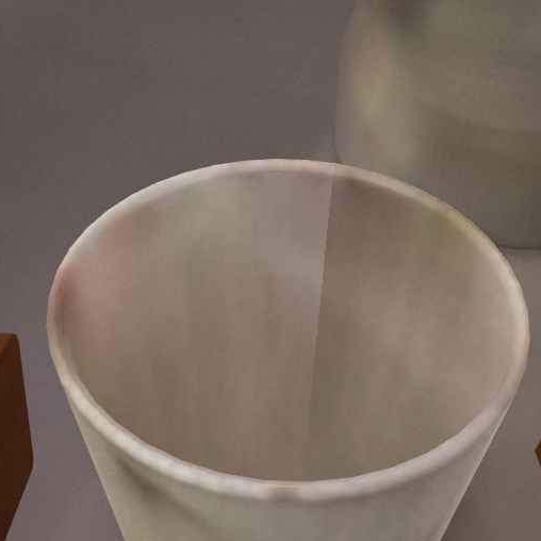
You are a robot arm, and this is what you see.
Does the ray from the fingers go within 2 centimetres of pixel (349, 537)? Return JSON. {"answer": false}
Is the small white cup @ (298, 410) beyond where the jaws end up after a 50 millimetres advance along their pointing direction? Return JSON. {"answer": true}
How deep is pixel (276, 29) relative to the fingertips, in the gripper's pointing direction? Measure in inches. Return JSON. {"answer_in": 11.4}
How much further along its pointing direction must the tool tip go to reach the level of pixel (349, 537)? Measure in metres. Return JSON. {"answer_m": 0.018}
